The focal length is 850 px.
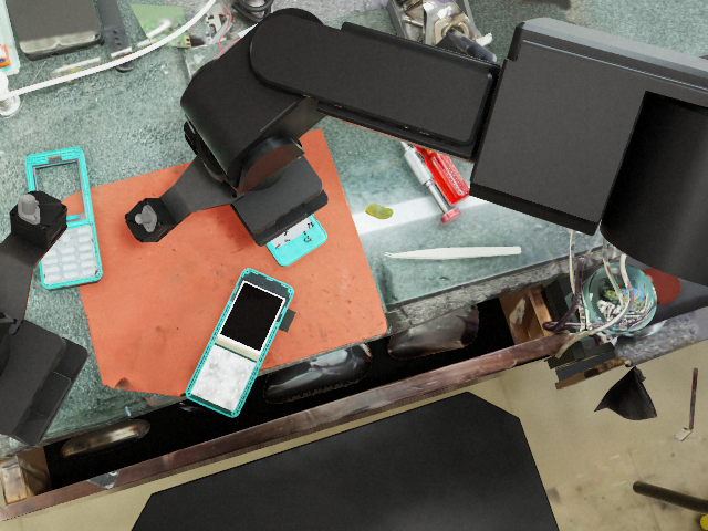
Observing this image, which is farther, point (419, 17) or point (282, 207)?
point (419, 17)

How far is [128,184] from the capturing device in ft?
2.494

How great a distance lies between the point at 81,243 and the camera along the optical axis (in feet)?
2.410

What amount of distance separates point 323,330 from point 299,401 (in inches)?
6.19

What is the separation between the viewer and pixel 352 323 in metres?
0.751

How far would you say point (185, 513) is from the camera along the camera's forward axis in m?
1.190

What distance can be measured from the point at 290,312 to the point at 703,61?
40.0cm

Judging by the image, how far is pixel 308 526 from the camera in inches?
47.37

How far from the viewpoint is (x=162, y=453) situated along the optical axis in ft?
2.790

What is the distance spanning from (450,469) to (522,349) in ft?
1.605

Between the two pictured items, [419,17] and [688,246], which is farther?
[419,17]

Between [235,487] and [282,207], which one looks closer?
[282,207]

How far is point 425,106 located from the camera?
48.8 centimetres

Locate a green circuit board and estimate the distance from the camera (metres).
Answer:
(147, 14), 0.802 metres

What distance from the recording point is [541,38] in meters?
0.453

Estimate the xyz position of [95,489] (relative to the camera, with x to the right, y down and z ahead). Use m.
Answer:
(-0.224, 0.195, 0.736)

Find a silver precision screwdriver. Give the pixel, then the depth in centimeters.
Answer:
(410, 155), 78.5 centimeters

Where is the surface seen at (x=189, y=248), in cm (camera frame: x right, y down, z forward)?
(-14.6, -1.5, 75.2)

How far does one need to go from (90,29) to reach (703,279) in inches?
22.86
